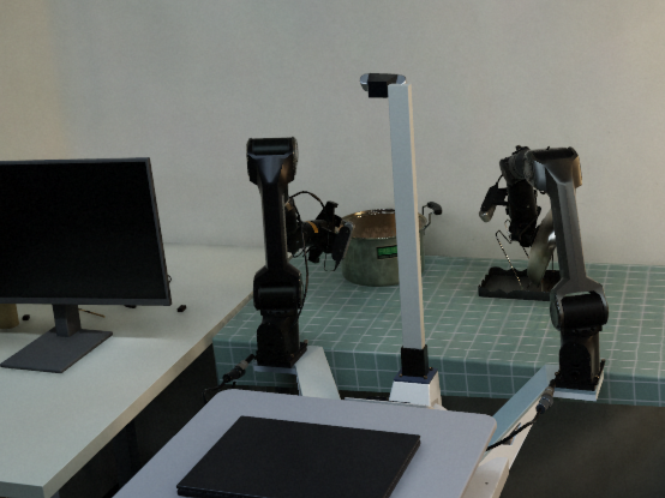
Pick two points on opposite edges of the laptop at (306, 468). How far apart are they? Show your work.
Physical span ≈ 32.5 cm
Opposite edges: (201, 457), (399, 479)
Span in the image = √((399 - 201)² + (479 - 457)²) = 199 px
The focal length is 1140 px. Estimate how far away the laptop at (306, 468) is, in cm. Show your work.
Depth = focal length · physical span / span in the image = 1140 · 32.5 / 199 = 186.2 cm
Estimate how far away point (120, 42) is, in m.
2.98
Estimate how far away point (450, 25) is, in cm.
269.4
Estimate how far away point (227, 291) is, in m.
2.73
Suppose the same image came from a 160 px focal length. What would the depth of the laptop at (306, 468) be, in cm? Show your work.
Depth = focal length · physical span / span in the image = 160 · 32.5 / 199 = 26.1 cm
